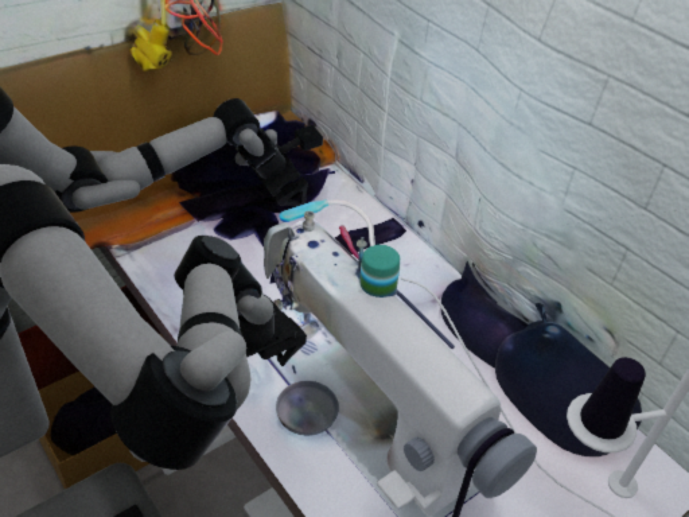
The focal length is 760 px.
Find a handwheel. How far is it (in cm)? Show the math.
Pixel: (493, 466)
Opposite edges: (478, 489), (528, 439)
Apparent span = sqrt((528 - 478)^2 + (489 - 439)^2) = 71 px
Physical span: about 8.9 cm
Distance = focal length * physical span / apparent span = 760 * 8.9 / 71 = 95.3 cm
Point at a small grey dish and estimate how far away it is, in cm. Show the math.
Pixel: (312, 411)
Opposite edges: (276, 408), (338, 408)
Apparent span = 338 - 276 = 62 px
Physical span: about 9.9 cm
Distance = focal length * physical span / apparent span = 760 * 9.9 / 62 = 121.4 cm
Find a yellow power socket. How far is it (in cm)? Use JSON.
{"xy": [148, 50], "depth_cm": 141.6}
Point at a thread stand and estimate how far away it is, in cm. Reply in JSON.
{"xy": [619, 482], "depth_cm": 112.9}
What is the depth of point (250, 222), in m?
1.486
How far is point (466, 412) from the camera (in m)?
0.952
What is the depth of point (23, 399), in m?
0.980
